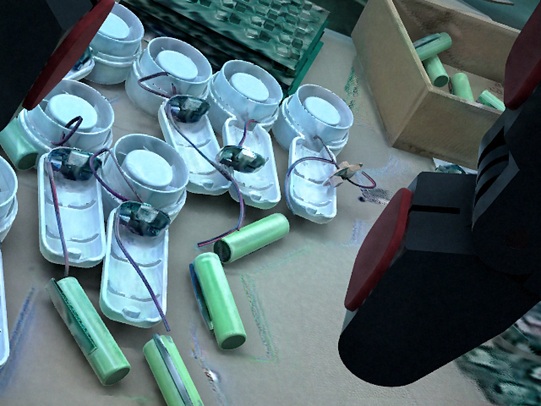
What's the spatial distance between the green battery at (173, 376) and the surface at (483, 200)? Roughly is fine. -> approximately 20 centimeters
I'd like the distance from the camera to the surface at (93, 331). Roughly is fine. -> approximately 38 centimeters
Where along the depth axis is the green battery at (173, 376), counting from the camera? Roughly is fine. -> approximately 38 centimeters
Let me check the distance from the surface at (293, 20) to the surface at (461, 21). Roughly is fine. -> approximately 17 centimeters
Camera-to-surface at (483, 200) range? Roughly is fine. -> approximately 22 centimeters
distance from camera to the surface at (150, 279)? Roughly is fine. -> approximately 43 centimeters
